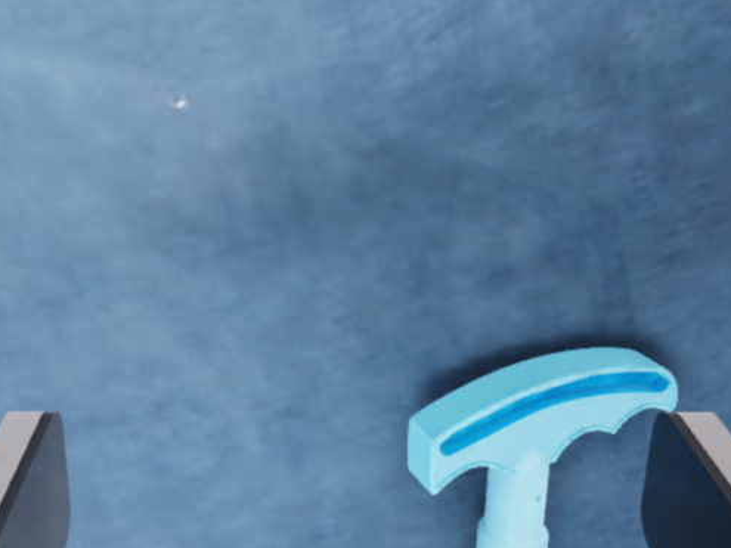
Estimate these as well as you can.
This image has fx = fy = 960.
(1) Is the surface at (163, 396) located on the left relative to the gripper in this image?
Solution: Yes.
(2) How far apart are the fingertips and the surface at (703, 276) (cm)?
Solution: 15.4
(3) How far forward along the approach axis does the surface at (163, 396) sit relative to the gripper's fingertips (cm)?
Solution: 8.6
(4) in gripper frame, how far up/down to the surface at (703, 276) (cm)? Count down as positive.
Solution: 2.0
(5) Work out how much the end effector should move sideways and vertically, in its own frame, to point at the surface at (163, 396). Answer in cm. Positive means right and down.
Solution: [-4.2, 4.1]
